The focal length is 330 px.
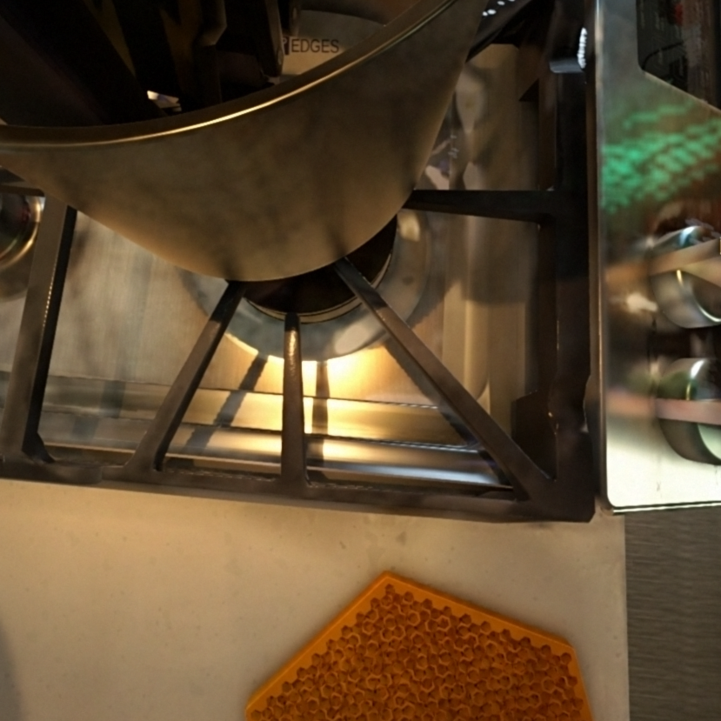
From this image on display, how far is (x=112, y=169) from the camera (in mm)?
55

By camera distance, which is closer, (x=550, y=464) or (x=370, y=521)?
(x=550, y=464)

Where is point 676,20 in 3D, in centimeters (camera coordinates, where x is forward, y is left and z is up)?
(20.2, -19.4, 21.4)

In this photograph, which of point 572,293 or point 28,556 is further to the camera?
point 28,556

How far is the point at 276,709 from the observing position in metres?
0.180

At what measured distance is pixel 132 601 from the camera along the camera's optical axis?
7.25 inches

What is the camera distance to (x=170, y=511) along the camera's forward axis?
18.6cm

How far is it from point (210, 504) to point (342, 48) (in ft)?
0.787

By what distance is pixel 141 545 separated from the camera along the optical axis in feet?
0.608

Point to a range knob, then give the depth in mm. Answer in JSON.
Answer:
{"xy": [680, 276], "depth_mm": 166}

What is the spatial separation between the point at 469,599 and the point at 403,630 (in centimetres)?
3.8

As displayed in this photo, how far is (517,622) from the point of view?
18.7 centimetres

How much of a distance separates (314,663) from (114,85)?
241mm

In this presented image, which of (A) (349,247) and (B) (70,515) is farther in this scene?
(B) (70,515)

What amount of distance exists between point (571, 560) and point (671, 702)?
145.0 cm

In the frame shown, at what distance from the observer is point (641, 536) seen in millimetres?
1105

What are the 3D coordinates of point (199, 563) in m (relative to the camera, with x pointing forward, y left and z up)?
(0.186, 0.092, -0.111)

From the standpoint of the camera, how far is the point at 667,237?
17.6cm
